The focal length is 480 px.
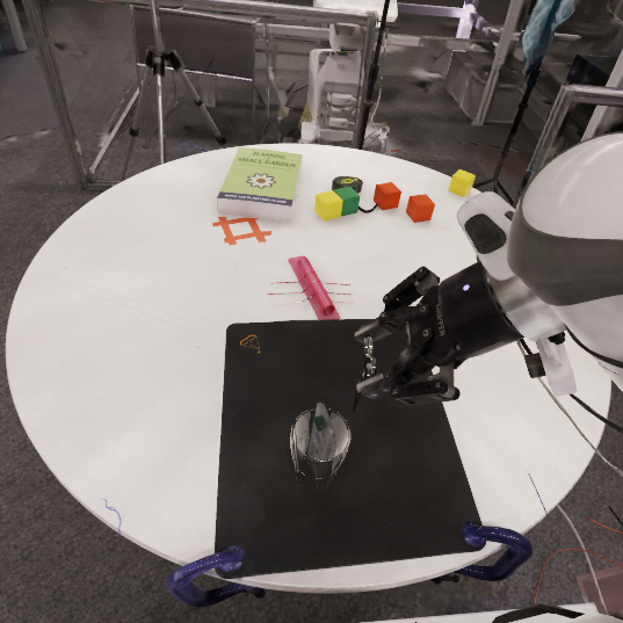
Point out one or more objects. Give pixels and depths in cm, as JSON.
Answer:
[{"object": "magenta long holder", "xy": [317, 301], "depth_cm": 95.0}, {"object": "blue clamp", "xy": [230, 558], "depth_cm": 62.1}, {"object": "green book", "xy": [265, 197], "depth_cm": 113.9}]

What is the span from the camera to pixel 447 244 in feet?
3.739

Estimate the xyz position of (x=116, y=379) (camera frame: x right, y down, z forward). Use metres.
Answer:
(-0.320, 0.111, 0.818)

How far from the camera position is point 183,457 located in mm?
731

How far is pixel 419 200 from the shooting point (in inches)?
46.26

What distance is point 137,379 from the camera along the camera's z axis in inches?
32.29

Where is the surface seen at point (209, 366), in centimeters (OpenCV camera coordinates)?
(-17.5, 9.2, 84.8)

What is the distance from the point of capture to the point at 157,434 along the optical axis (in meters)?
0.754

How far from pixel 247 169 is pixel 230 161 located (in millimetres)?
136

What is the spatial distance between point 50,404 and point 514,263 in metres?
0.758

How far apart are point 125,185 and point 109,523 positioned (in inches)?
32.90

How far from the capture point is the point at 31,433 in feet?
2.445

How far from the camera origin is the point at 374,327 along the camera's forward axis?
19.45 inches

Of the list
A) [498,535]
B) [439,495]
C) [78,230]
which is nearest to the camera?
[498,535]

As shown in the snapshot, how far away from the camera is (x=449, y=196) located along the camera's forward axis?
1292 mm

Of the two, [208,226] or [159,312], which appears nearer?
[159,312]

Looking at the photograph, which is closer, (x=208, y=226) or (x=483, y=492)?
(x=483, y=492)

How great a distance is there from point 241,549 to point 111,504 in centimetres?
19.0
